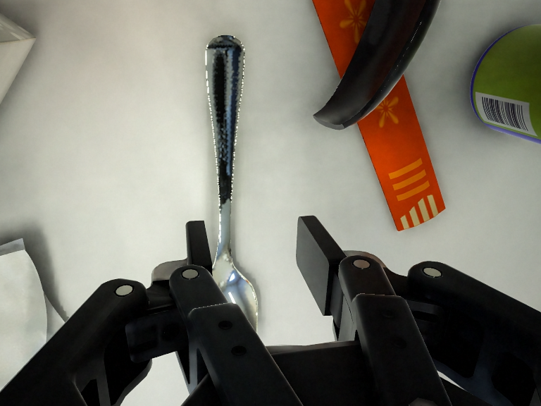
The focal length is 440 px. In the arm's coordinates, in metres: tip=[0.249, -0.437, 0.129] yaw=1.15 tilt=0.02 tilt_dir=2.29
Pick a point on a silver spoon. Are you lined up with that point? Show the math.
Silver spoon: pixel (224, 74)
Spot straight below the gripper: (231, 190)
Gap right in the image: about -0.004 m
Gap up in the image: about 0.057 m
Image right, in the arm's axes = (cos(yaw), sin(yaw)) = (cos(1.15), sin(1.15)) = (0.408, 0.913)
Image up, in the arm's axes = (-sin(yaw), cos(yaw)) = (-0.913, 0.408)
Move = gap right * image right + gap up * image up = -0.004 * (0.408, 0.913) + 0.057 * (-0.913, 0.408) = (-0.054, 0.020) m
Target = tip + move = (0.249, -0.437) + (-0.054, 0.020) = (0.195, -0.417) m
Distance to move = sqrt((-0.054)^2 + 0.020^2) = 0.058 m
Lined up (within 0.02 m)? 0.058 >= 0.02, so no
